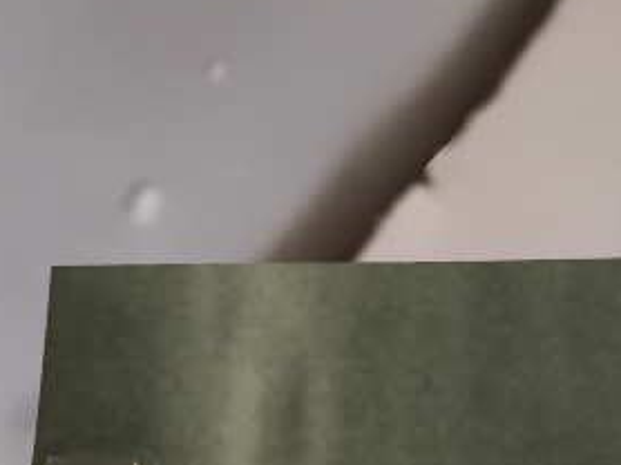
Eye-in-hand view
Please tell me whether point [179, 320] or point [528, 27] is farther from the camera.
Point [528, 27]
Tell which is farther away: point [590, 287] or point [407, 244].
Point [407, 244]
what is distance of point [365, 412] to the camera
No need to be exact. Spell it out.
Nine centimetres
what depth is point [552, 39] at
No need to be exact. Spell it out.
Sixteen centimetres
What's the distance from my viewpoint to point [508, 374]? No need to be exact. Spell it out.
Nine centimetres
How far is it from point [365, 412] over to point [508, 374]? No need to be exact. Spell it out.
One centimetre
